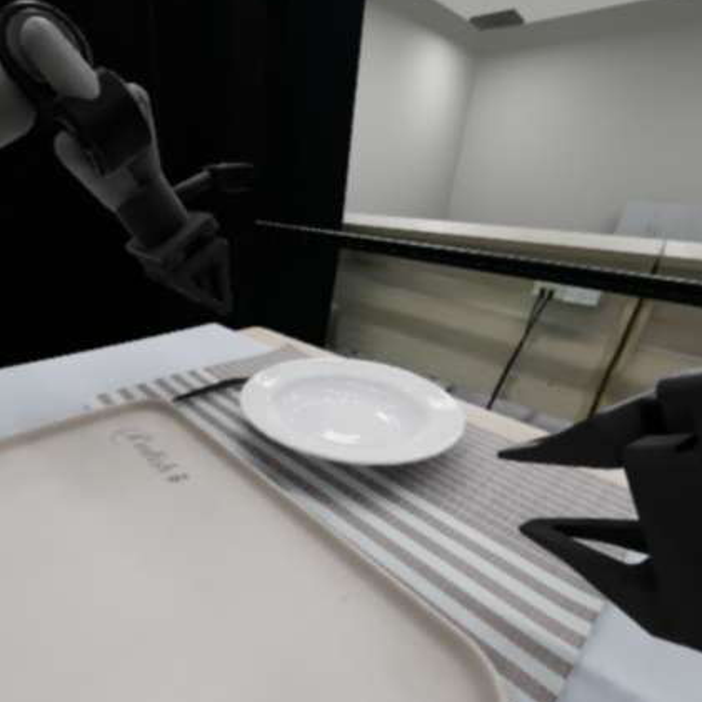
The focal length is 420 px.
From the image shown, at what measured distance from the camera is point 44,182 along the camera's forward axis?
1219 mm

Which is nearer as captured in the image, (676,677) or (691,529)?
(691,529)

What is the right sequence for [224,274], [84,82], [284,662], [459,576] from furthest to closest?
[224,274], [84,82], [459,576], [284,662]

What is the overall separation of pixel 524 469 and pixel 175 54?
70.16 inches

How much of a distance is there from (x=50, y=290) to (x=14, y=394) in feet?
3.633

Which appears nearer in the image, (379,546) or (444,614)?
(444,614)

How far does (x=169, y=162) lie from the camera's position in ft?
5.199

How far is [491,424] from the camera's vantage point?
52.2 cm

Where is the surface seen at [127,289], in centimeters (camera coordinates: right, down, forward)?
(-85.2, -22.5, 150.0)

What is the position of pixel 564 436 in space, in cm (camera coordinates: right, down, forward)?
(8.3, 3.6, 18.1)

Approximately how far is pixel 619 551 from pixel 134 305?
5.350ft

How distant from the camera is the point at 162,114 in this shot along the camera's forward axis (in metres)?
1.524

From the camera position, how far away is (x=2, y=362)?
1209 millimetres

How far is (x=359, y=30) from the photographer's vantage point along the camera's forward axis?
134.4 cm

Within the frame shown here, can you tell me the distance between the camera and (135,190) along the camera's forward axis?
0.363 m

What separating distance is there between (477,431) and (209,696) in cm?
35.2

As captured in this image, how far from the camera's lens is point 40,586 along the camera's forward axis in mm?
199

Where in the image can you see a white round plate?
[386,397]
